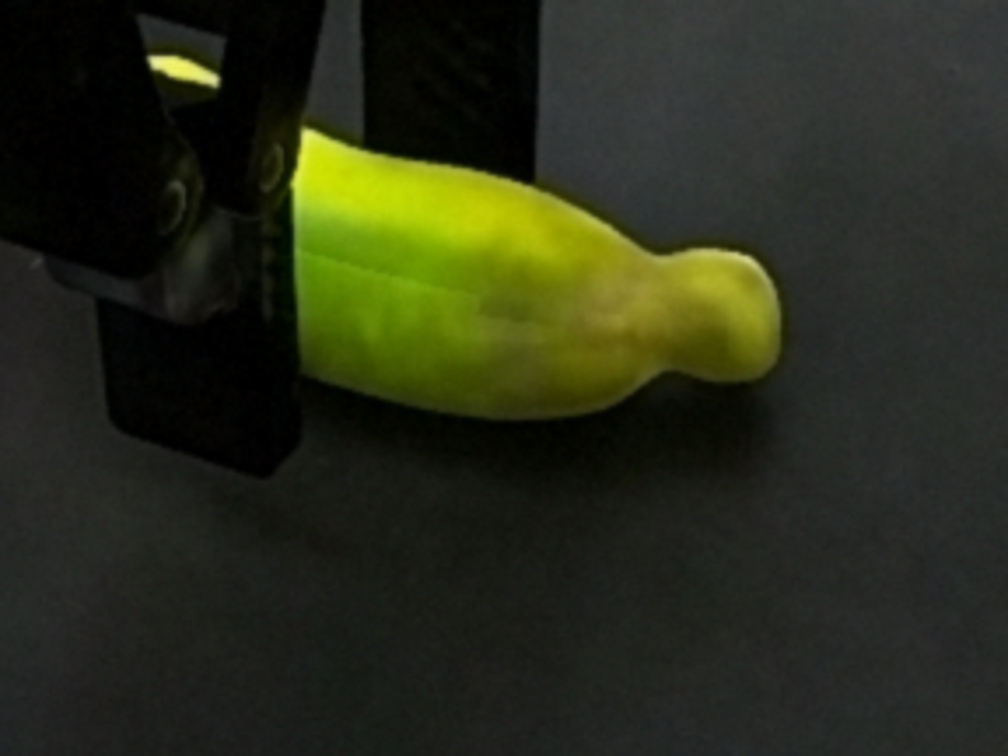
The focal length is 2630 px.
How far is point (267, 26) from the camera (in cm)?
25.4
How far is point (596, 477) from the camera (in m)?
0.312
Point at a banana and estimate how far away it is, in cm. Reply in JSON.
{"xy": [393, 288], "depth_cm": 30.2}
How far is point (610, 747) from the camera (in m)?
0.278
